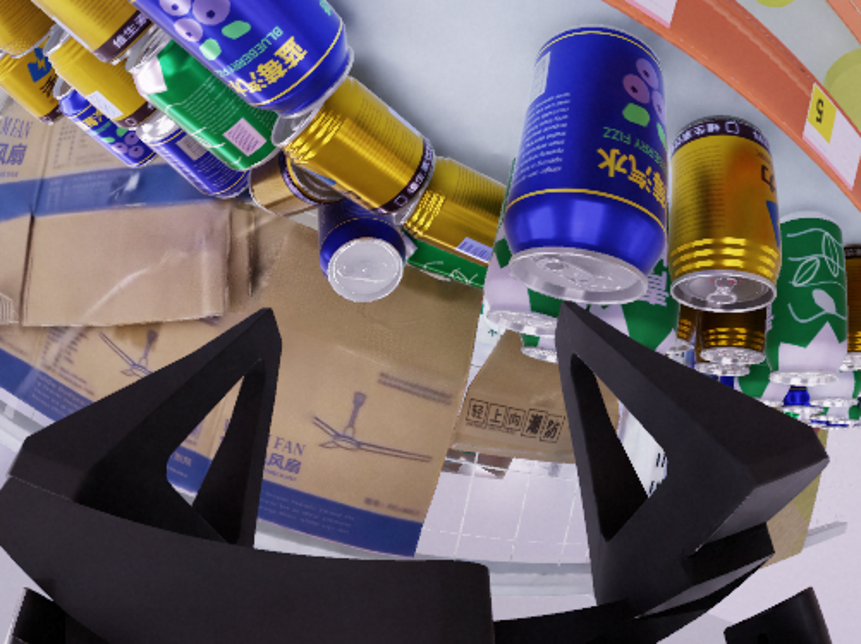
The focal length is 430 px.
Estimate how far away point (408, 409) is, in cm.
36.0
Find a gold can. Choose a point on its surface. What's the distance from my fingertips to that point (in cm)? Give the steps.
Where the fingertips would meet: pixel (416, 323), depth ≈ 11.7 cm
Gold can: pixel (346, 121), depth ≈ 23.0 cm
Ahead = object depth - fingertip depth = 23.0 - 11.7 = 11.3 cm
Right of the fingertips ≈ -3.9 cm
Down from the fingertips ≈ -9.5 cm
Distance = sqrt(ahead^2 + right^2 + down^2) = sqrt(11.3^2 + (-3.9)^2 + (-9.5)^2) = 15.3 cm
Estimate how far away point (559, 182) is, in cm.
13.9
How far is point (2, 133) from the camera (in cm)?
32.3
